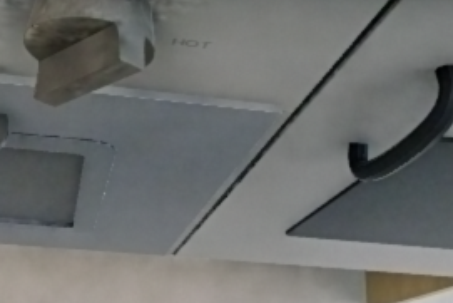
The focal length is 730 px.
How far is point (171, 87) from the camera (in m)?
0.28
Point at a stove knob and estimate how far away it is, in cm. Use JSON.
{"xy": [112, 15], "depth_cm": 20.5}
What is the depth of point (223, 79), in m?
0.27
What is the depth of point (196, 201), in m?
0.42
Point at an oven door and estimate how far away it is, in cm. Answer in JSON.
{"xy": [91, 164], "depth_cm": 35.9}
